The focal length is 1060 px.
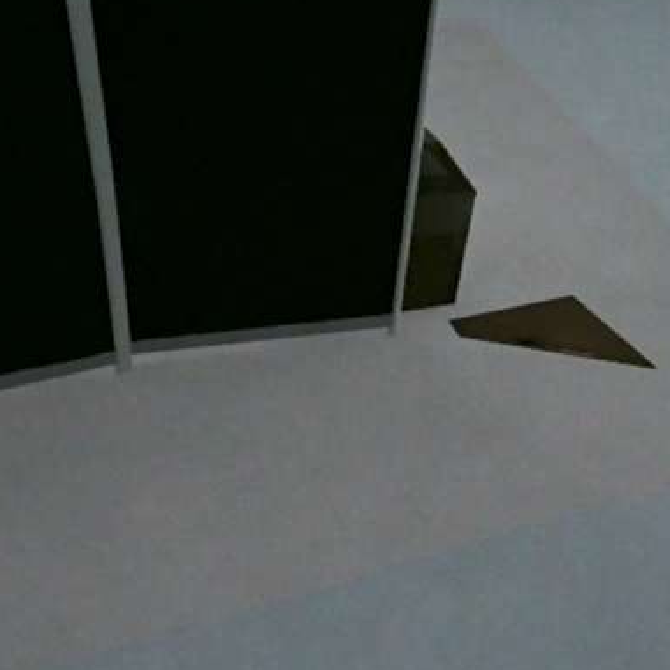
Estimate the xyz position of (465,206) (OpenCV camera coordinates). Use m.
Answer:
(0.260, -0.258, 2.143)

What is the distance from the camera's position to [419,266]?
2205 millimetres

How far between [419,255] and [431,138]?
0.265 metres

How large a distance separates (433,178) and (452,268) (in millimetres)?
192

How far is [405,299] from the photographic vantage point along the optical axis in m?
2.254

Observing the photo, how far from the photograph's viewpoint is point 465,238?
7.214ft

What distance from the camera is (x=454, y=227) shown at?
85.50 inches

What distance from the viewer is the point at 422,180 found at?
7.150 feet

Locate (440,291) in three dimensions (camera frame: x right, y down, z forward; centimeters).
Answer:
(22.4, -9.5, 227.1)

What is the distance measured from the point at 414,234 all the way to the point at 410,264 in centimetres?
7.1

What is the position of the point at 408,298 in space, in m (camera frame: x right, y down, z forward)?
(0.155, -0.078, 2.254)

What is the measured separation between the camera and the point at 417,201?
2096mm

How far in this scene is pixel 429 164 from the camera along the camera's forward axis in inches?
86.94

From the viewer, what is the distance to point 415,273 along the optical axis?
2.215 m

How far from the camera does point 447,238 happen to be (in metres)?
2.180

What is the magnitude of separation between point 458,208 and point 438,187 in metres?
0.087

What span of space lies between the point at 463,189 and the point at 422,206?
0.394 feet

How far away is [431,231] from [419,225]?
0.110 feet
